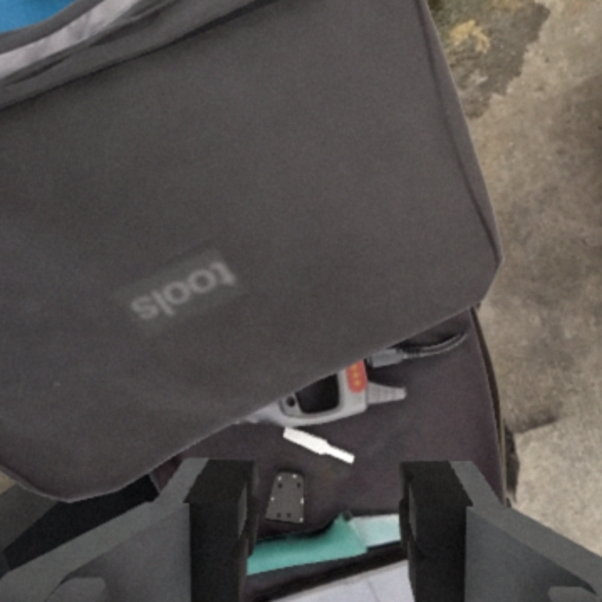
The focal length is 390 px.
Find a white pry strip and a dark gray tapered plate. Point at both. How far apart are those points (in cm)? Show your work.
White pry strip: at (302, 440), depth ≈ 27.5 cm
Dark gray tapered plate: at (284, 497), depth ≈ 27.6 cm
Gap across the image ≈ 4.2 cm
Depth gap = 27.6 - 27.5 = 0.1 cm
Total distance = sqrt(gap across the image^2 + depth gap^2) = sqrt(4.2^2 + 0.1^2) = 4.2 cm
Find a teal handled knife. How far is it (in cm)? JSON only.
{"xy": [344, 532], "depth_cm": 26.6}
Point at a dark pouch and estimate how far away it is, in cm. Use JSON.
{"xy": [79, 188], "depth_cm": 11.5}
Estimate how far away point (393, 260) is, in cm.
15.3
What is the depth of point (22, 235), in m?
0.119
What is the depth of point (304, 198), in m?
0.128
